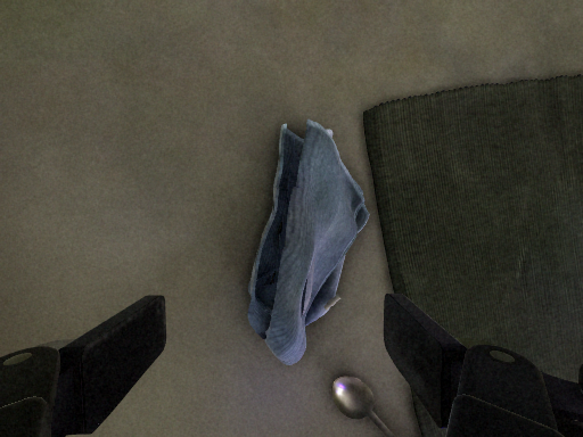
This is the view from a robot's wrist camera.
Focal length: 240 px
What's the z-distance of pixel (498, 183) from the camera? Roughly 23.4cm.
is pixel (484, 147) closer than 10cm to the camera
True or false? false
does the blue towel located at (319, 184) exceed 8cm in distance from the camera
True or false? true
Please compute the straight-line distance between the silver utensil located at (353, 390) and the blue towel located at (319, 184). ~18.8cm
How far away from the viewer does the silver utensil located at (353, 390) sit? Its depth is about 21.6cm.
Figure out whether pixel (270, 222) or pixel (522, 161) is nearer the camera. Closer: pixel (270, 222)
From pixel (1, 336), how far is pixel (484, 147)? Somewhere around 42.6cm.
